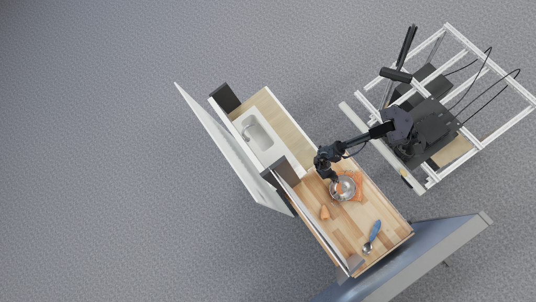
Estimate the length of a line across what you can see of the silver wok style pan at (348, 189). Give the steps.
True size ≈ 9.7 cm
Edges: (329, 189), (355, 186)
Apparent size = √((355 − 329)² + (189 − 186)²) = 26 px
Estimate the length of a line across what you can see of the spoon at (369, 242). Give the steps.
True size ≈ 13.1 cm
Edges: (364, 254), (380, 221)
Apparent size = √((380 − 364)² + (254 − 221)²) = 37 px
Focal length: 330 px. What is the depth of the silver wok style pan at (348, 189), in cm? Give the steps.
Distance = focal length × true size ÷ apparent size = 330 × 9.7 ÷ 26 = 123.1 cm
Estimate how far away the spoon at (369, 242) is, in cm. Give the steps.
Distance = focal length × true size ÷ apparent size = 330 × 13.1 ÷ 37 = 116.8 cm
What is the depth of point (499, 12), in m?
1.895
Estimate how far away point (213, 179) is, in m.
1.992
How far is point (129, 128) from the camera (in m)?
2.198
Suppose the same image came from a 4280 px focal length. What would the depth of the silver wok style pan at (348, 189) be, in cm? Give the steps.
Distance = focal length × true size ÷ apparent size = 4280 × 9.7 ÷ 26 = 1596.8 cm
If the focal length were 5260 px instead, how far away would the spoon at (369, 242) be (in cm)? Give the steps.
Distance = focal length × true size ÷ apparent size = 5260 × 13.1 ÷ 37 = 1862.3 cm
